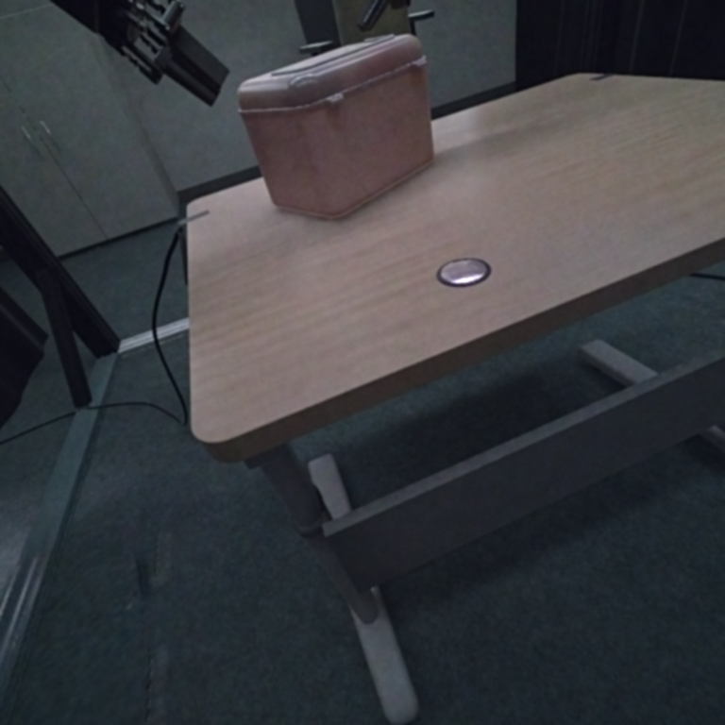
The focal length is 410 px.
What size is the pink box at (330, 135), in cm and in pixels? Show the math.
Physical span ~ 24.0 cm
Endpoints: (256, 161), (429, 101)
Span in the image = sqrt((429 - 256)**2 + (161 - 101)**2) = 183 px
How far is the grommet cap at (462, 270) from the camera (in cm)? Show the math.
Physical span ~ 3.8 cm
Endpoints: (441, 270), (486, 270)
Span in the image = 486 - 441 = 45 px
Depth = focal length * physical span / span in the image = 410 * 3.8 / 45 = 34.6 cm
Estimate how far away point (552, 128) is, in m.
0.601
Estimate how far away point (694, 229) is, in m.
0.340
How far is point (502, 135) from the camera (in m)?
0.627
